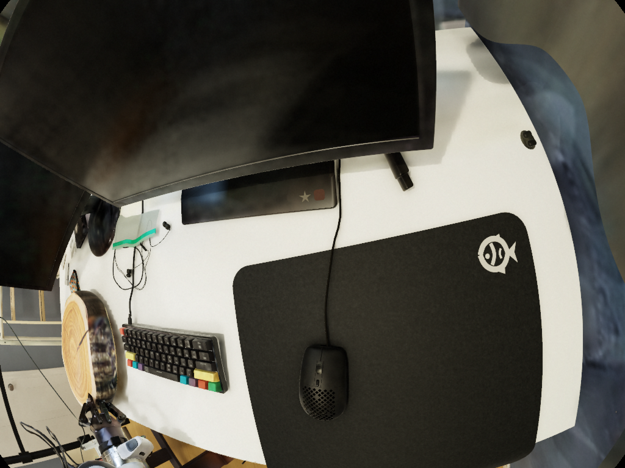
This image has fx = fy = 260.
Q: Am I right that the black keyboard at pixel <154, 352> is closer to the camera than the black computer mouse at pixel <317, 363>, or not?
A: no
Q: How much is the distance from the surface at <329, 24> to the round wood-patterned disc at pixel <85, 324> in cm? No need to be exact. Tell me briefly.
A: Estimated: 74 cm.
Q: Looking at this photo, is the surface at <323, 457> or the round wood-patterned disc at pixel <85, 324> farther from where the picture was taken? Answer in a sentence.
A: The round wood-patterned disc at pixel <85, 324> is more distant.
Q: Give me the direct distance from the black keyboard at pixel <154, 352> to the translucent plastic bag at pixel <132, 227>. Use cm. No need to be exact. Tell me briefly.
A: Roughly 29 cm.
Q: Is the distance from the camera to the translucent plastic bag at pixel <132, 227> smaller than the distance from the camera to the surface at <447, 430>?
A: no
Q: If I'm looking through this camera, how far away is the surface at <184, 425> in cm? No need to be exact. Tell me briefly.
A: About 41 cm from the camera.
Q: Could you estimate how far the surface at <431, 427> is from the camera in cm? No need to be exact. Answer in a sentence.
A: The depth is 27 cm.
